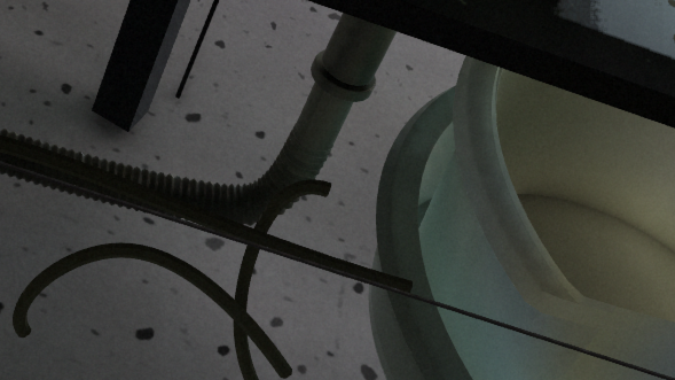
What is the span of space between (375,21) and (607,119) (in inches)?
21.44

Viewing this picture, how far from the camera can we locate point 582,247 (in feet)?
3.429

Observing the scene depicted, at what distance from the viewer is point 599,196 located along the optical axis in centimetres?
106.9

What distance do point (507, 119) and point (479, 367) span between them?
20.4 cm

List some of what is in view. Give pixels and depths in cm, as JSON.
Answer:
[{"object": "wire", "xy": [85, 258], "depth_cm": 67.3}]

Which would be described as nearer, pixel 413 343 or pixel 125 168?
pixel 413 343

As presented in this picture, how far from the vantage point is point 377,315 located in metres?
0.900

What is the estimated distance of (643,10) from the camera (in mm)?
549

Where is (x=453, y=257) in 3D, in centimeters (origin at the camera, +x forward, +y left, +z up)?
(82.1, -6.4, -3.8)

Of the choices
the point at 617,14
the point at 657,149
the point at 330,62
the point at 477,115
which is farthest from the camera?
the point at 657,149

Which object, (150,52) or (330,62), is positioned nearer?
(330,62)

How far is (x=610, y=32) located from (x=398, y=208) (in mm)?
320

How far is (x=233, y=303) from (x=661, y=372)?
8.45 inches

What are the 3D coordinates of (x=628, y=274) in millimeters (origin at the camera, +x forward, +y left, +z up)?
(1043, -206, -60)

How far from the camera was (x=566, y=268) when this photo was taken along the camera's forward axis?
1.025m

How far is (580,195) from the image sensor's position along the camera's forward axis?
3.509 feet

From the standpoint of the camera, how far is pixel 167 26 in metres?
1.361

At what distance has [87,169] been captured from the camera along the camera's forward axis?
0.627 m
